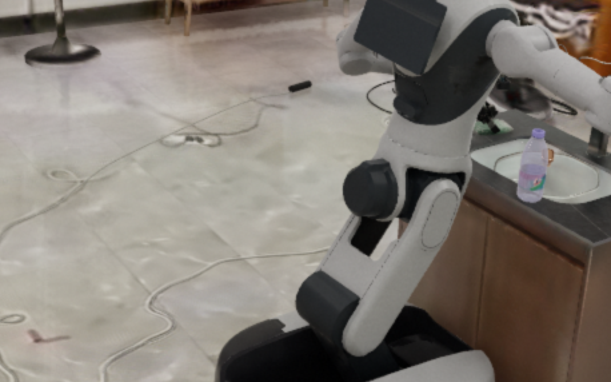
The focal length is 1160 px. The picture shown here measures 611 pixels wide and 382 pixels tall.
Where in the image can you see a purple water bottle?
(536, 147)

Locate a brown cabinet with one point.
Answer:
[530,353]

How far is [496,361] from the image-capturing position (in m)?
3.30

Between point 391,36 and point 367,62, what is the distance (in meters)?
0.46

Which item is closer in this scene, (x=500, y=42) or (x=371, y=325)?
(x=500, y=42)

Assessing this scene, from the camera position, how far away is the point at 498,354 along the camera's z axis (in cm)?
328.9

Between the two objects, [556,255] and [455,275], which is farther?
[455,275]

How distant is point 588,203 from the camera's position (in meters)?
3.08

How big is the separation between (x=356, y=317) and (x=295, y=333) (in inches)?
12.30

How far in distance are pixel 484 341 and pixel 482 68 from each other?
908mm

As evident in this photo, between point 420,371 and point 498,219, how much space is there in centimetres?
48.2

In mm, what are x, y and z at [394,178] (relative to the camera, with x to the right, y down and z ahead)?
(222, -32, 2909)

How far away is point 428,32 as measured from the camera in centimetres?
269.4

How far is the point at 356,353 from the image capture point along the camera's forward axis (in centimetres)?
297.7

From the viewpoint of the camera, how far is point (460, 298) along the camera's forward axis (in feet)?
11.10

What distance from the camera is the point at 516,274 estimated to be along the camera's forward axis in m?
3.15

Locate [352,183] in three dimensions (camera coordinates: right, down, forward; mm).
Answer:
(119, -19, 2926)

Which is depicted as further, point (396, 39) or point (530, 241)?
point (530, 241)

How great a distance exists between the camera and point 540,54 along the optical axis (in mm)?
2614
